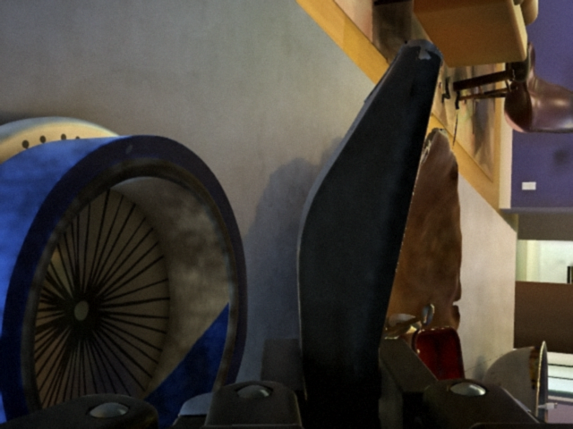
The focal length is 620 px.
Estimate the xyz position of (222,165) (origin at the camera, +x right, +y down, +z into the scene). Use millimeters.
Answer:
(-26, -19, 247)

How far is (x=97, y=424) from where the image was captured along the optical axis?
7.2 cm

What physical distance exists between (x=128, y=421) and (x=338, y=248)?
0.048 m

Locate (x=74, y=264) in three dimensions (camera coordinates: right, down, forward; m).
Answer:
(-0.057, 0.013, 0.165)

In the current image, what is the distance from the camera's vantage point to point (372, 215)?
103 millimetres

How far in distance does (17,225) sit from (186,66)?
11.7 centimetres

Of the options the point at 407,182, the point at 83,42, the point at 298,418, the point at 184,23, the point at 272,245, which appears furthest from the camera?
the point at 272,245

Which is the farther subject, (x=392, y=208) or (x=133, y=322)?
(x=133, y=322)

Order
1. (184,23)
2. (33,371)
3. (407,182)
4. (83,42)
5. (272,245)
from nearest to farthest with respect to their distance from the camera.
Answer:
1. (407,182)
2. (33,371)
3. (83,42)
4. (184,23)
5. (272,245)

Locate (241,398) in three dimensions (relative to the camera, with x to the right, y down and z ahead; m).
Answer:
(-0.006, 0.024, 0.081)

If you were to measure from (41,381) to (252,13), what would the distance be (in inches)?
6.94

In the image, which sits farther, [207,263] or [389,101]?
[207,263]

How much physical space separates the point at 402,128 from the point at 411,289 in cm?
34.1

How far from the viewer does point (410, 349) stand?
4.59 inches

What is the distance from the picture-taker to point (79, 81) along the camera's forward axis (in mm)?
178

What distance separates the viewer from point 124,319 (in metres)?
0.183

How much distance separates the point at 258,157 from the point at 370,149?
171 mm

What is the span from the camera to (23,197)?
0.128m

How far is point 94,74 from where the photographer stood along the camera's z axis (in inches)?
7.20

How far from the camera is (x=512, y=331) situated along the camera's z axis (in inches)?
45.39

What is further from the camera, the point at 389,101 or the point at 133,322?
the point at 133,322

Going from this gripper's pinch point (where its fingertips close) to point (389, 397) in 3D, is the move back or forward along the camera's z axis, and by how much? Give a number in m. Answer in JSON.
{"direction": "back", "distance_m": 0.026}

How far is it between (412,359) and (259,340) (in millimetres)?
171

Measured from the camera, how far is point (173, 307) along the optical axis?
202 millimetres

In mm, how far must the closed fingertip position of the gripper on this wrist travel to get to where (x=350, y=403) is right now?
24

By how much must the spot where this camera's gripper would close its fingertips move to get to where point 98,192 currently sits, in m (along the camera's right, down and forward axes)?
(-0.052, -0.040, 0.011)

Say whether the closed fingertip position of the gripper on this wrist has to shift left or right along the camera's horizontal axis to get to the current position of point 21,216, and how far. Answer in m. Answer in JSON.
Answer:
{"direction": "left", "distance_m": 0.063}
